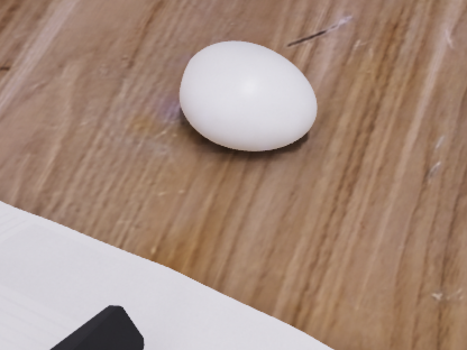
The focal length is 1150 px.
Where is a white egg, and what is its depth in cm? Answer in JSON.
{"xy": [272, 111], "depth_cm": 46.3}
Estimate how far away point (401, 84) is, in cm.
52.4
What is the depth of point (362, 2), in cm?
56.1
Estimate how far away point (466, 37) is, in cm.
54.9
